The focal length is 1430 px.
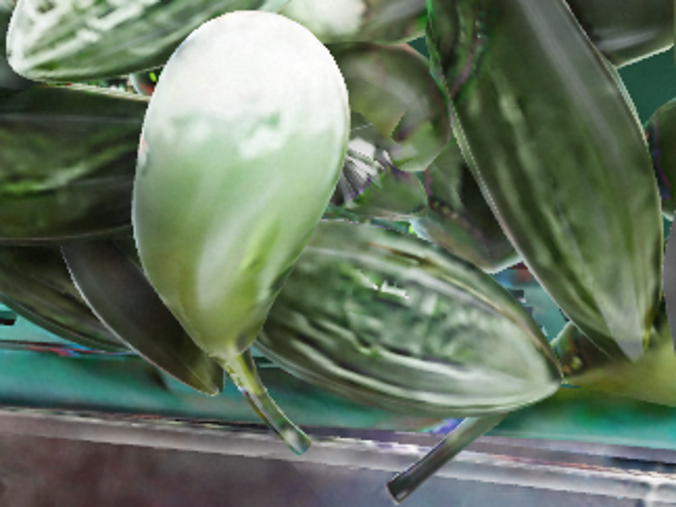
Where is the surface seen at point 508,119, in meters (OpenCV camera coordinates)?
(0.034, -0.027, 0.293)

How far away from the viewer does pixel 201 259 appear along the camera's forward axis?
269 millimetres

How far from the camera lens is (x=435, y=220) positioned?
321 mm

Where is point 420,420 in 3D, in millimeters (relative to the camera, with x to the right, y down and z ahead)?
(19, 38, 329)

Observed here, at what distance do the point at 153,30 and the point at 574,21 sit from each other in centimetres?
8.5

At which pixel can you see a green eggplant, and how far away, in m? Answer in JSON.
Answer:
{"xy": [255, 92], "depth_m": 0.257}

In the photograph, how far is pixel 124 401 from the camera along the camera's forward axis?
328mm

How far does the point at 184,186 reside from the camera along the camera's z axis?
261mm

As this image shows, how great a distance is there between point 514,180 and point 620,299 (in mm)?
34

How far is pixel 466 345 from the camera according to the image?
0.298 m

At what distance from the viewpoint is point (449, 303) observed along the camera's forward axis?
0.976 ft

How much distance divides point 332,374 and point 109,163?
6.5 centimetres

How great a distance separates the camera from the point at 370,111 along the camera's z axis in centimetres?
29.5

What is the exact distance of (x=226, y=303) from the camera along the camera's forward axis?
0.915 ft
